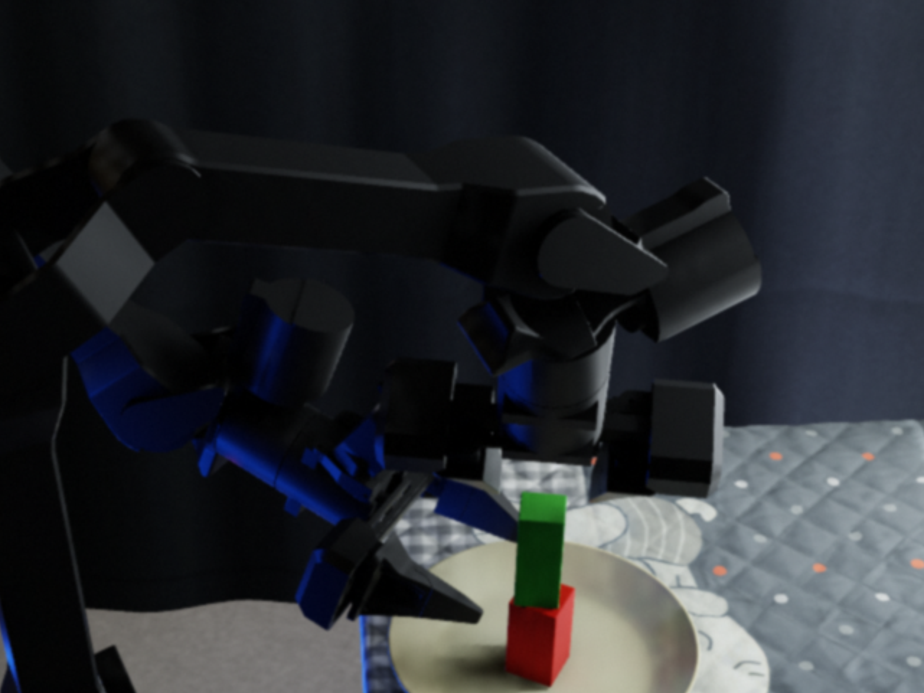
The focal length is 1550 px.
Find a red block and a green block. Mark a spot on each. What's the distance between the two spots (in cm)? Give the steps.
Red block: pixel (538, 644), depth ≈ 96.4 cm
Green block: pixel (539, 536), depth ≈ 92.2 cm
Gap in the image plane ≈ 7.1 cm
Depth gap = 96.4 - 92.2 = 4.2 cm
Total distance = sqrt(gap in the image plane^2 + depth gap^2) = sqrt(7.1^2 + 4.2^2) = 8.2 cm
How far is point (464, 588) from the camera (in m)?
1.04
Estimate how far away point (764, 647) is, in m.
1.01
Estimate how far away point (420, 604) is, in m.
0.94
